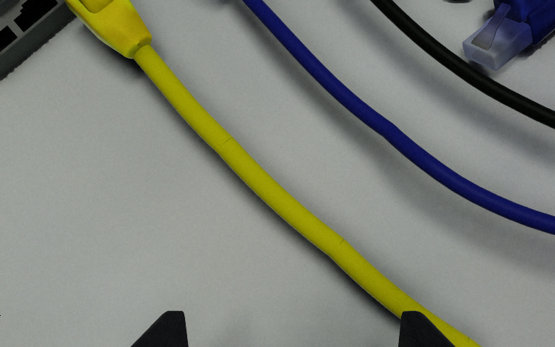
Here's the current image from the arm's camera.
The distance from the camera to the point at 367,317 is 0.167 m.
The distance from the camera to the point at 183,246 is 0.172 m.
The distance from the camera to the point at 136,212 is 0.174 m.
